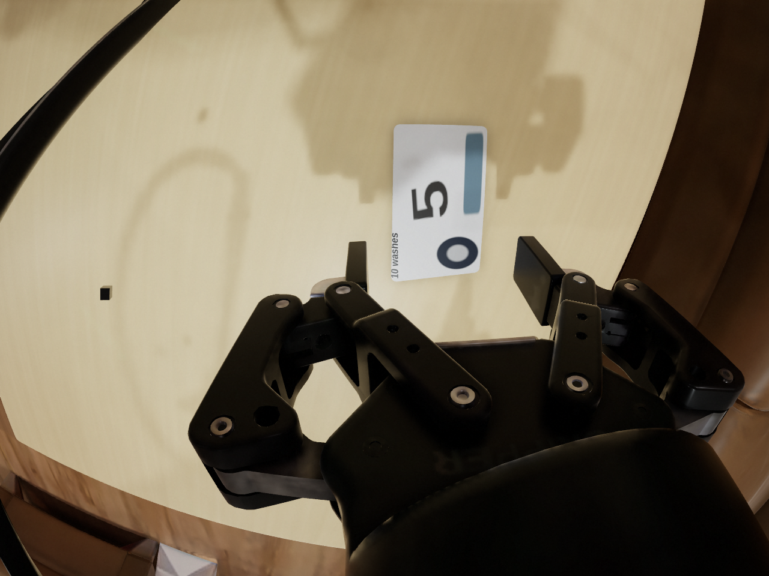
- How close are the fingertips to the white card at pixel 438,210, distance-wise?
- 4.3cm
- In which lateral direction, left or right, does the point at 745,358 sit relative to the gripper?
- right
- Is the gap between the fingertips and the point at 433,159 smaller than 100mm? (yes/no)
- yes
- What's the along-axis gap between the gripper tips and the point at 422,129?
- 4.7cm
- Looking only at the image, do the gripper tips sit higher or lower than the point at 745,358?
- higher
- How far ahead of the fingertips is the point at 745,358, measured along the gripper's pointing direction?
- 6.6cm
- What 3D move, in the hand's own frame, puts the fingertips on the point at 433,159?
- 0.2cm to the right; 3.2cm up; 4.5cm forward
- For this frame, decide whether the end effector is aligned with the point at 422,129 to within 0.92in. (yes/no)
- no
